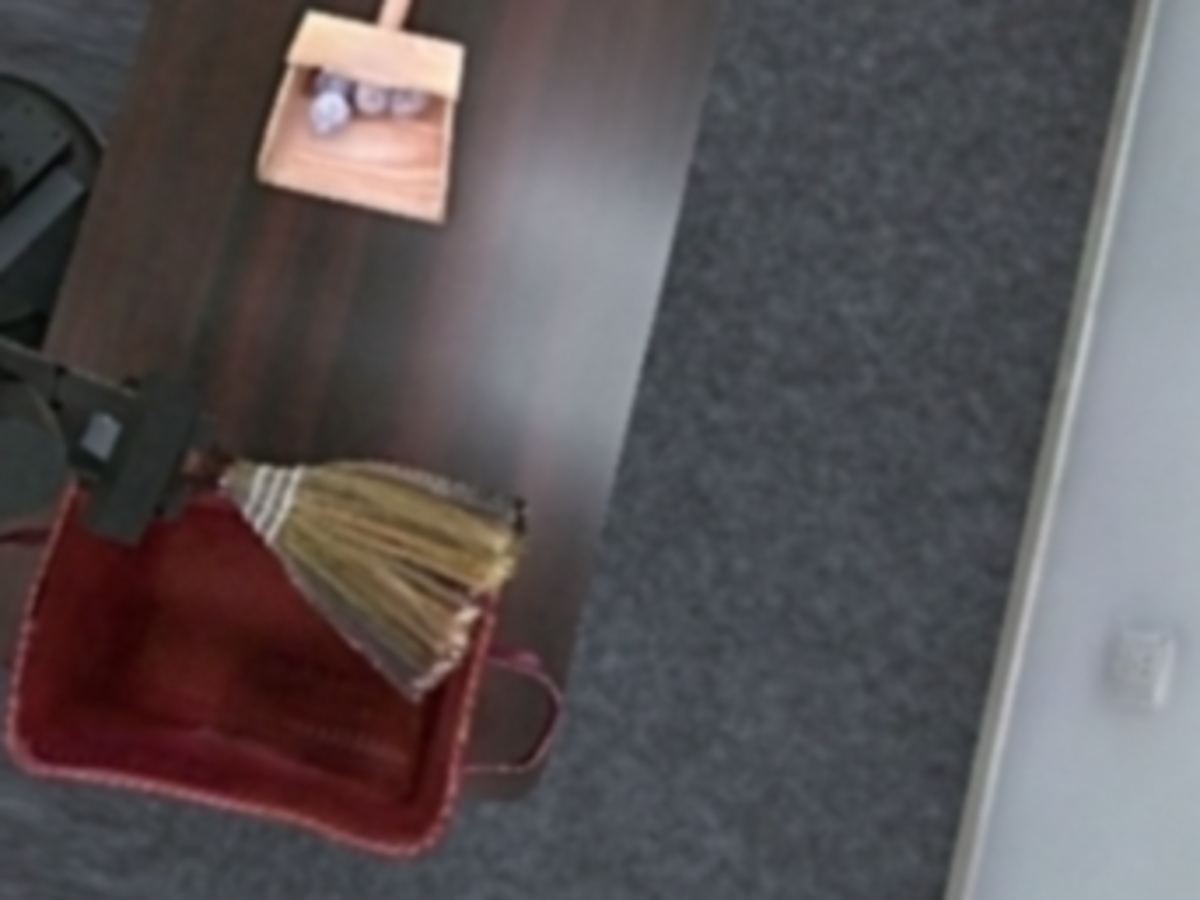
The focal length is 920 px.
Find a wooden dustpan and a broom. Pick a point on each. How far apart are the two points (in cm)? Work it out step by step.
Wooden dustpan: at (351, 162), depth ≈ 97.6 cm
Broom: at (362, 544), depth ≈ 64.2 cm
Offset across the image ≈ 37.0 cm
Depth offset = 97.6 − 64.2 = 33.4 cm
Straight-line distance = √(offset across the image² + depth offset²) = √(37.0² + 33.4²) = 49.8 cm
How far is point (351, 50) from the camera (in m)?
0.930
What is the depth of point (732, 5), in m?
1.785
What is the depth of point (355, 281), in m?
0.968
